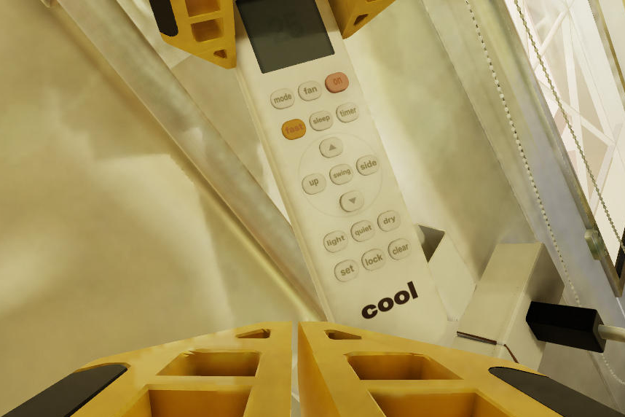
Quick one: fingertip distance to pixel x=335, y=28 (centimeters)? 13.3 centimetres
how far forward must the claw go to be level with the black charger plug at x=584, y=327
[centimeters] 19.8 centimetres
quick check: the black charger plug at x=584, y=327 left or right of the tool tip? right
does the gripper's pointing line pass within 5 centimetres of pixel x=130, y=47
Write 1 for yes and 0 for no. 0
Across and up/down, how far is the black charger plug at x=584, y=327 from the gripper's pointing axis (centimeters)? 24.7 centimetres right; 13.3 centimetres down
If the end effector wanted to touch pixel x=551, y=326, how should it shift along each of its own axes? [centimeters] 23.5 centimetres right; 14.4 centimetres down; 21.6 centimetres forward
